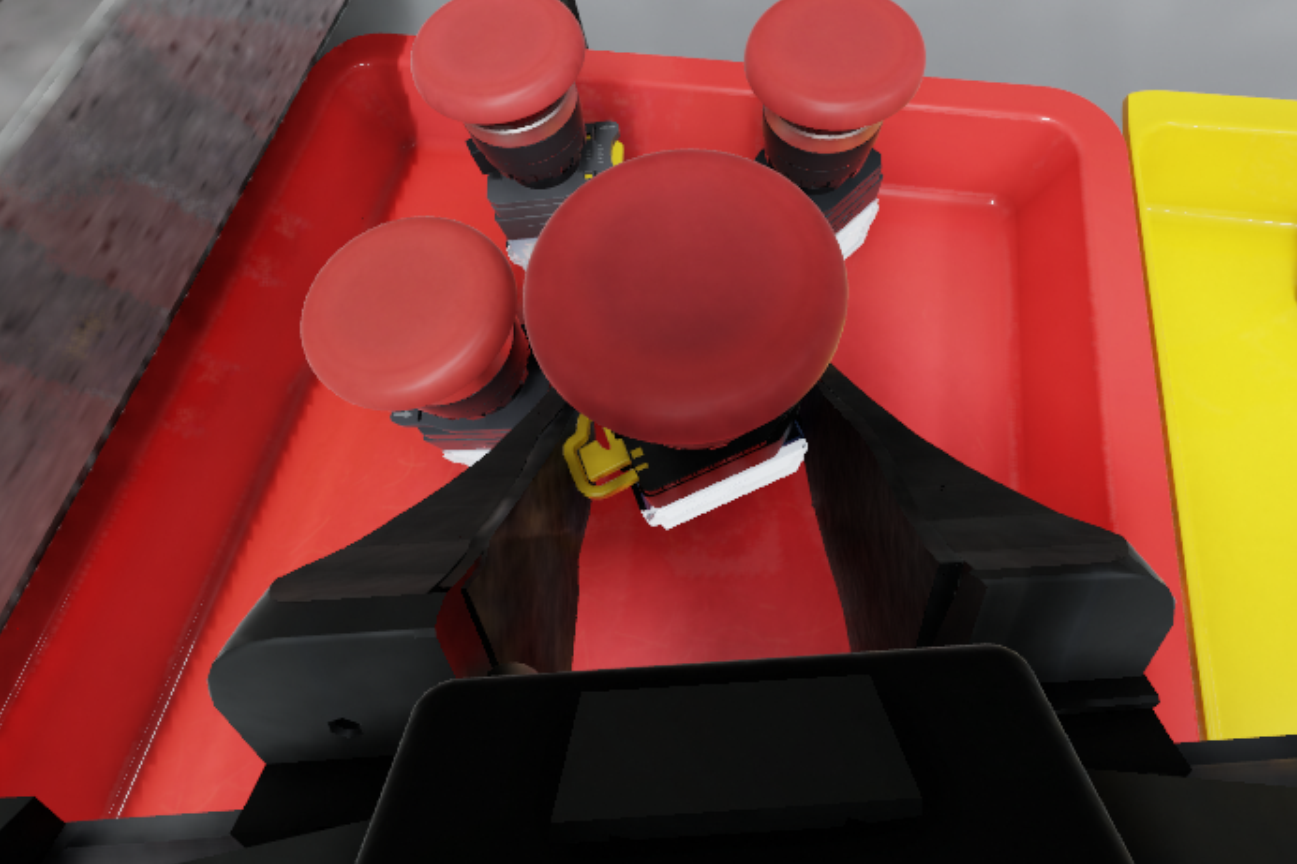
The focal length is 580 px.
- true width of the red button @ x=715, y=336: 3.4 cm
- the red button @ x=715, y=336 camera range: 6.0 cm
